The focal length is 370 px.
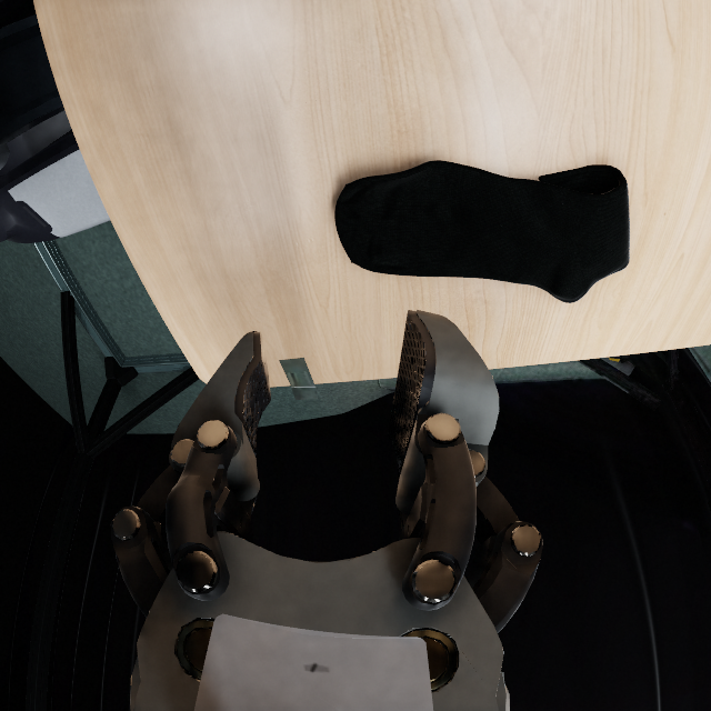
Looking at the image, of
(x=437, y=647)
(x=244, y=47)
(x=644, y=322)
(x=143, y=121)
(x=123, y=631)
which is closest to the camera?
(x=437, y=647)

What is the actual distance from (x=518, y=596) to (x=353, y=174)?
0.655ft

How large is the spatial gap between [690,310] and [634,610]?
3.786ft

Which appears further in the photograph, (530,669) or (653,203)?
(530,669)

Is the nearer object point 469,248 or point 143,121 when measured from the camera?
point 143,121

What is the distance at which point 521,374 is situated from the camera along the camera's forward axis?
4.430 ft

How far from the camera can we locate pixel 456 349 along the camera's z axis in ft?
0.285

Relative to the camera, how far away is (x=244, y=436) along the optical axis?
94 millimetres

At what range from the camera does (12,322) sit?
1.087 metres

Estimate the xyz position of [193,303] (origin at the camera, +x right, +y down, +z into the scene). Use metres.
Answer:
(-0.119, -0.038, 0.254)

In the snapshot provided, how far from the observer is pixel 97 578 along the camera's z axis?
1.192 meters

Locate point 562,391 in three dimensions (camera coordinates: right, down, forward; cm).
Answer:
(84.3, 14.7, 133.9)

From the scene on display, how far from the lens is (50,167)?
0.377 m

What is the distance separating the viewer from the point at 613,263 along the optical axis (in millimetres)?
199

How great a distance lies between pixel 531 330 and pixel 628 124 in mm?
175

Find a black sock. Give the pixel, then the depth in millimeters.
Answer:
(462, 233), 210 millimeters

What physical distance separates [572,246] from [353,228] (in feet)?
0.454

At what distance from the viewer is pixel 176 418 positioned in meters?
1.578
